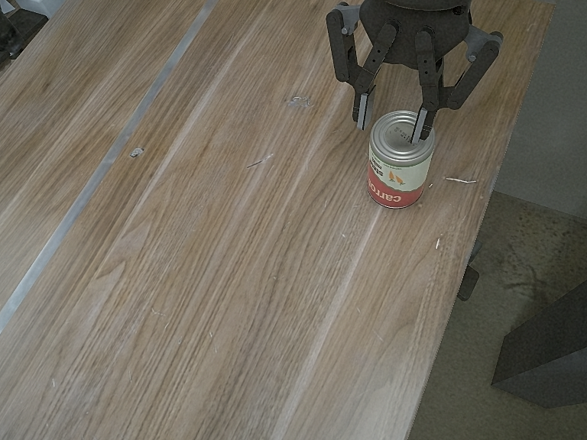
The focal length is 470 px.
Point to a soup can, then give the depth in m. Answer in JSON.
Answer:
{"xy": [404, 173], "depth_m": 0.476}

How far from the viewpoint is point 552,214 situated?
1.44 meters

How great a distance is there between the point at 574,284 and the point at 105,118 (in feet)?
4.27

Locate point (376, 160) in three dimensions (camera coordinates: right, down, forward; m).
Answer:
(0.085, -0.061, 0.482)

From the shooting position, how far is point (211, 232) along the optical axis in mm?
566

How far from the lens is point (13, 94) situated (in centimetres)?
70.6

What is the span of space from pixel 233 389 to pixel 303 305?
11.4cm

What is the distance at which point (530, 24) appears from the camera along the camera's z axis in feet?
2.11

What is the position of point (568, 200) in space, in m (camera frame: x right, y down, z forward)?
(0.795, -0.056, 1.376)

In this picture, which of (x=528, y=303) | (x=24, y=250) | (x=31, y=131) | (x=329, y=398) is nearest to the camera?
(x=329, y=398)

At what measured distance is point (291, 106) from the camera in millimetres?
632

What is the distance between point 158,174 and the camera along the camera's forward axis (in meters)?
0.61

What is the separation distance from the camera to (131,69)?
0.70m

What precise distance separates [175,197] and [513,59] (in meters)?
0.48

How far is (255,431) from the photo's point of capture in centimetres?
46.6

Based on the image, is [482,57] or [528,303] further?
[528,303]

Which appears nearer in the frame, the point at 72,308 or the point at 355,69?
the point at 355,69

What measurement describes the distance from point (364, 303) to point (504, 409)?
3.111 feet
